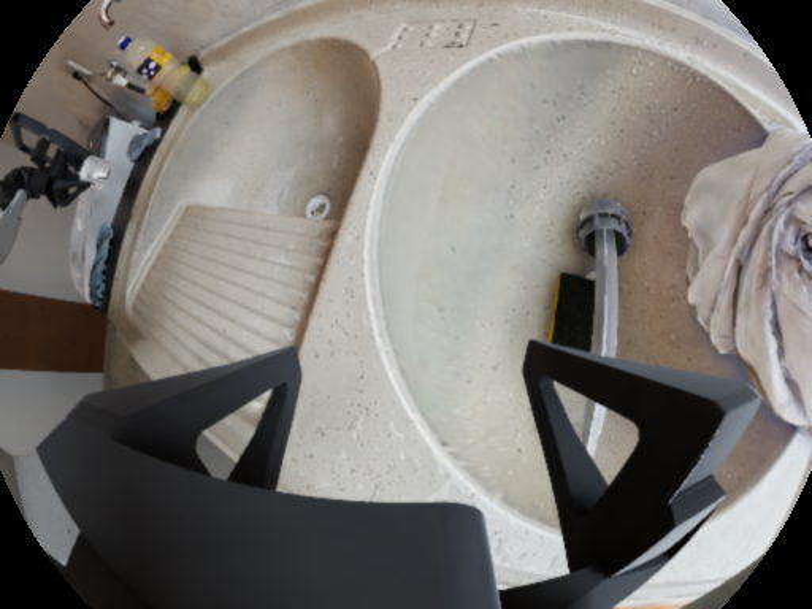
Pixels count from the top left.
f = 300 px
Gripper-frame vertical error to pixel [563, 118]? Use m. 0.161 up
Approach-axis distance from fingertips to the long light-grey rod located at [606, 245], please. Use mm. 233
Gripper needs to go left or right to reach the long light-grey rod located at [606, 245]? right
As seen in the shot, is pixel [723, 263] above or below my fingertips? above
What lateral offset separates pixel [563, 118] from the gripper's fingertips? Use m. 0.198 to the right
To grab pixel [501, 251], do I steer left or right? right
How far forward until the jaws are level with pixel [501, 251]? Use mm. 283
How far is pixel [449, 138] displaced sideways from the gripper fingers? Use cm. 4.3 to the right
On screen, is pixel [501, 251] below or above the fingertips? above
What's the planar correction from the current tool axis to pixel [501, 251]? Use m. 0.123 to the right, 0.024 down
